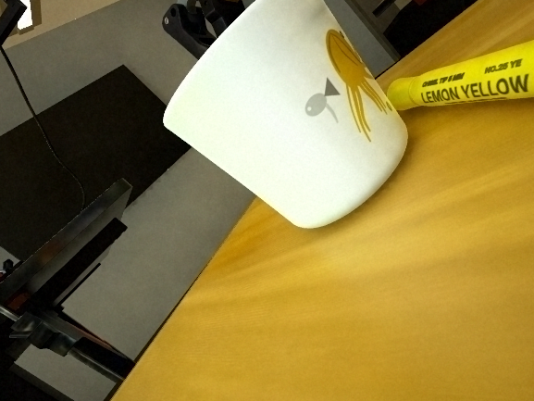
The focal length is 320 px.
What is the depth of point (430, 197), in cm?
11.1
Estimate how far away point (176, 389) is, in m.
0.150
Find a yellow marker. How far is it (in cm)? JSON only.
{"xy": [518, 75], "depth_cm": 9.9}
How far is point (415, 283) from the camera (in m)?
0.088
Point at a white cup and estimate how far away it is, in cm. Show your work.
Position in the image: (254, 103)
Edge pixels: (220, 35), (376, 190)
Span in the image = sqrt((376 - 220)^2 + (190 - 35)^2) = 220 px
Physical span: about 8.6 cm
Distance = focal length * physical span / span in the image = 320 * 8.6 / 220 = 12.5 cm
